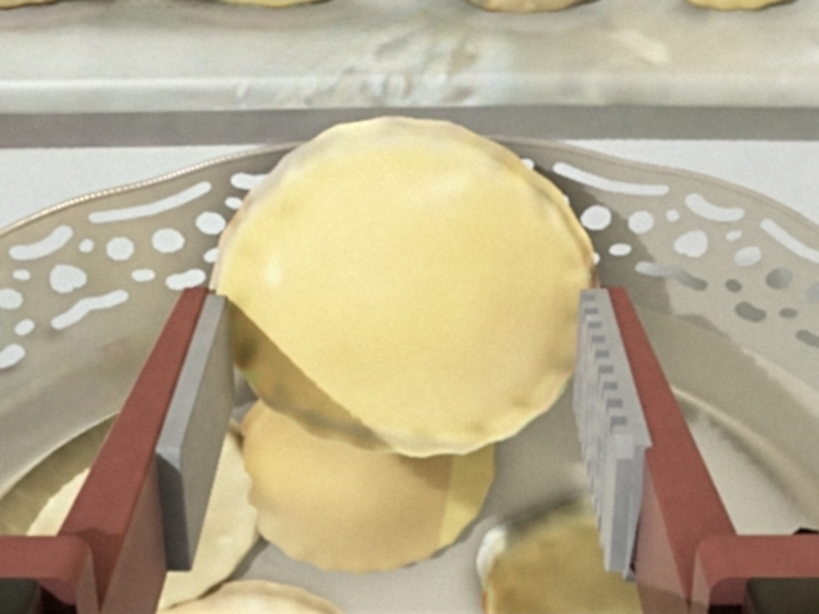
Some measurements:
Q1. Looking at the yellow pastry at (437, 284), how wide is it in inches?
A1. 2.1 inches.

